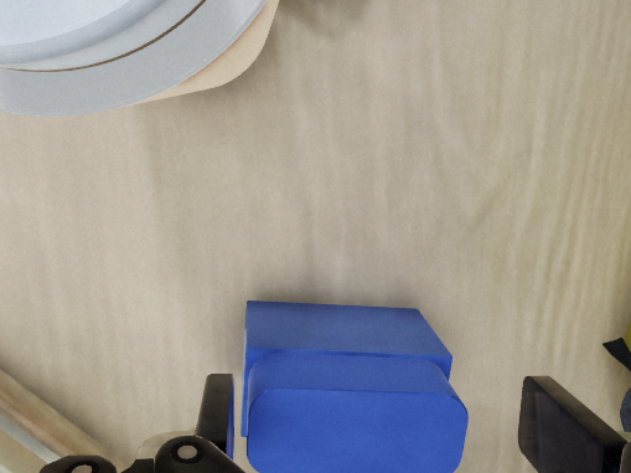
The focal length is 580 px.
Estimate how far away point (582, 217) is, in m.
0.20
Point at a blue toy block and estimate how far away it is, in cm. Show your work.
Pixel: (322, 405)
Edges: (241, 387), (459, 398)
Size in the image = √((459 − 241)² + (398 − 387)²) = 218 px
Actual size ≈ 6.1 cm
Depth = focal length × actual size ÷ size in the image = 580 × 6.1 ÷ 218 = 16.2 cm
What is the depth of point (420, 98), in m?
0.19
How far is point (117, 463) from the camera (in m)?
0.22
